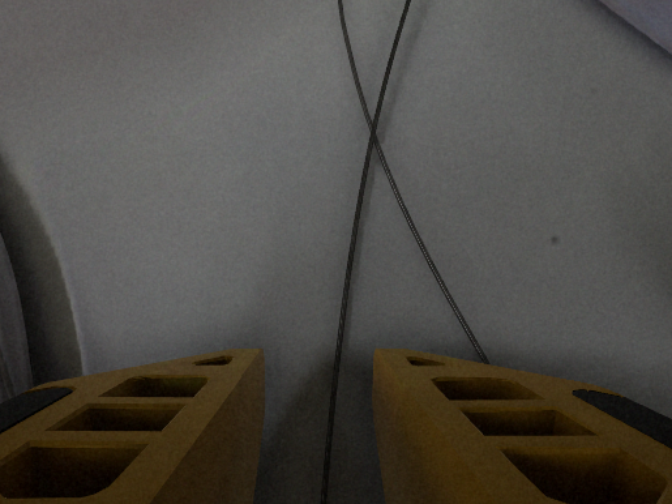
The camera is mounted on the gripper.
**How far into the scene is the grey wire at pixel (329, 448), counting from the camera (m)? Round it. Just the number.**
0.10

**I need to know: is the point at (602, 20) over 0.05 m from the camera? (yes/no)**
Yes.

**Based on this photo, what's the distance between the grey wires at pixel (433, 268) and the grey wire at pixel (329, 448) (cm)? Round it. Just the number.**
4

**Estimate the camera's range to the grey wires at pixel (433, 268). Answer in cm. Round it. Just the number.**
11

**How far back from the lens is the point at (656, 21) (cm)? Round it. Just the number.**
13

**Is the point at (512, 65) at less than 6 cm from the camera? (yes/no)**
No.

